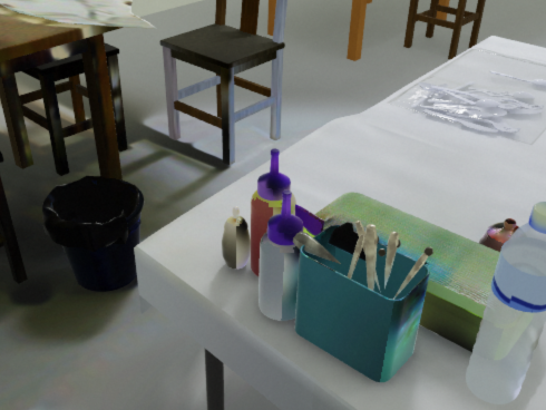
more distant: the squeeze bottle near x=279, y=279 or the clear plastic bag near x=450, y=75: The clear plastic bag.
more distant: the chair near x=195, y=47 or the turquoise utensil caddy near x=366, y=314: The chair.
more distant: the wooden table near x=26, y=33 or the clear water bottle near x=505, y=342: The wooden table.
more distant: pixel x=539, y=279 or pixel x=91, y=290: Pixel x=91, y=290.
